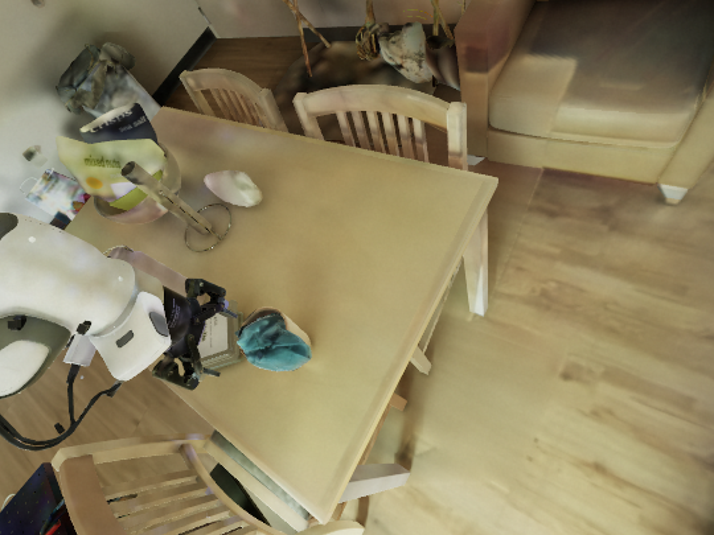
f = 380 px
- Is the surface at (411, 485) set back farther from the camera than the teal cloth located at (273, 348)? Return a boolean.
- True
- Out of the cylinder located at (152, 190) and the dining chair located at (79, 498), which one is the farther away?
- The cylinder
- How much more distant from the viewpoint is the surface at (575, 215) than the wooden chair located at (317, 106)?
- ~0.50 metres
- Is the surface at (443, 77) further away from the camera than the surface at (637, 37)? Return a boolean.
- True
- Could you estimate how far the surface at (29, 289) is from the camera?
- ~0.32 metres
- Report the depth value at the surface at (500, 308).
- ~1.46 metres
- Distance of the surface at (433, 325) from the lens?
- ~1.32 metres
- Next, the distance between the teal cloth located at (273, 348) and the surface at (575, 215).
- ~1.33 metres
